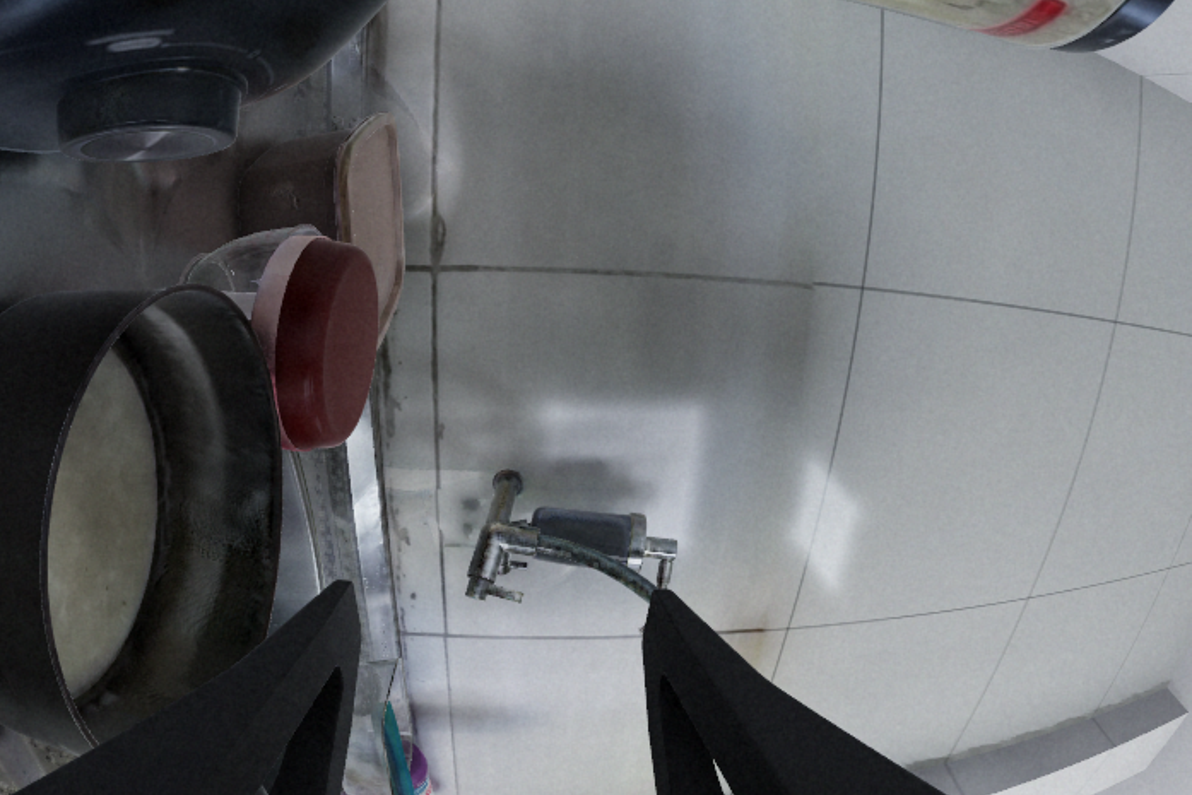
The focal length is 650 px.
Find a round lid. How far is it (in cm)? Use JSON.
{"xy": [332, 294], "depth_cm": 30.4}
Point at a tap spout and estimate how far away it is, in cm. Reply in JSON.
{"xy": [565, 549], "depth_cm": 60.0}
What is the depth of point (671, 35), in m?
0.552
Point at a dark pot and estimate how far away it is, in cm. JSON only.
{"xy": [41, 429], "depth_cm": 13.9}
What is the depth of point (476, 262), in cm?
62.9
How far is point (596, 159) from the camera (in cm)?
59.5
